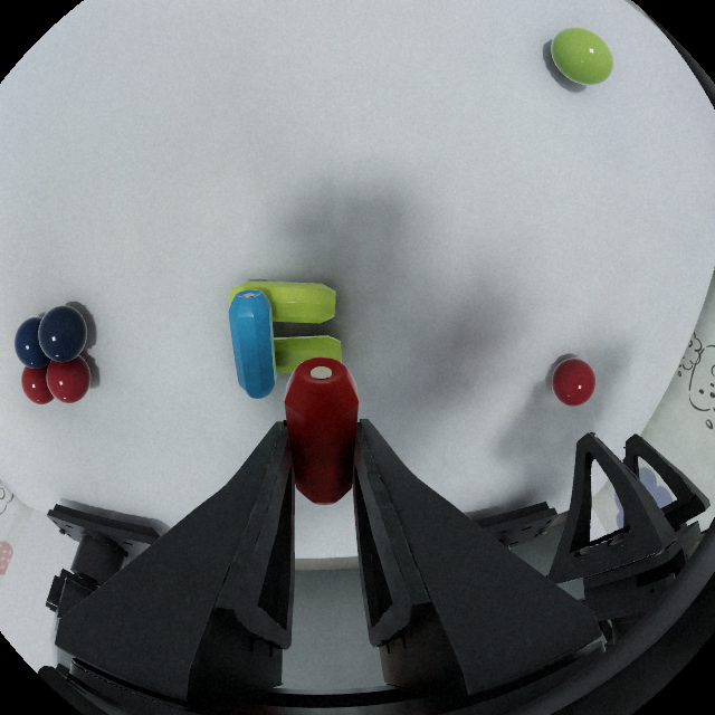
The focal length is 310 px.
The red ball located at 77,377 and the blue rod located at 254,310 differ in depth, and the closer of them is the blue rod.
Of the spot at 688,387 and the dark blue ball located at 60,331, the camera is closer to the dark blue ball located at 60,331.
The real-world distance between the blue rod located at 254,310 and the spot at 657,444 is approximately 0.51 m.
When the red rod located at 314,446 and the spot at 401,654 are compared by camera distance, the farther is the red rod located at 314,446.
